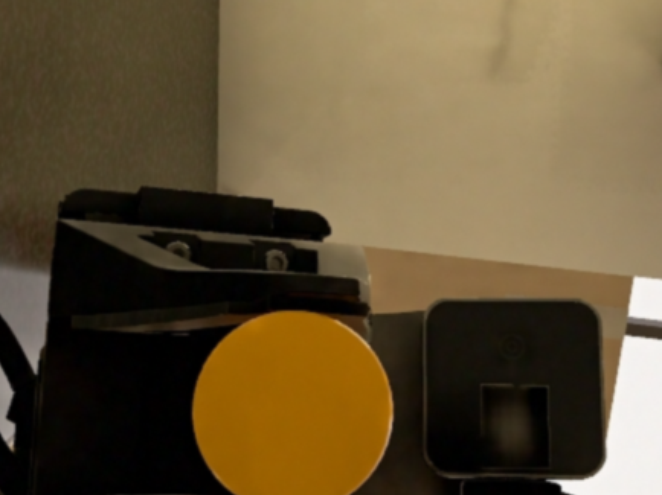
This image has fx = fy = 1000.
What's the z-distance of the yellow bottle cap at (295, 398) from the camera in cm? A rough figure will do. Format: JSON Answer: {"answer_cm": 14}
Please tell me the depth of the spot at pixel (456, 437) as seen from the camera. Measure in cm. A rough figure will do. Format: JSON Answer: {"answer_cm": 23}
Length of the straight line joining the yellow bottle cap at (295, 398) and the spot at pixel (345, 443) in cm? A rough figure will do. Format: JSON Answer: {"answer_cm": 1}
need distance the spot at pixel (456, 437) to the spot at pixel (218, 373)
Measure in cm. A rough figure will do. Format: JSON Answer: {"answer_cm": 10}
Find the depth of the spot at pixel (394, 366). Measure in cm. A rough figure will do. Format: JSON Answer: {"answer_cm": 26}
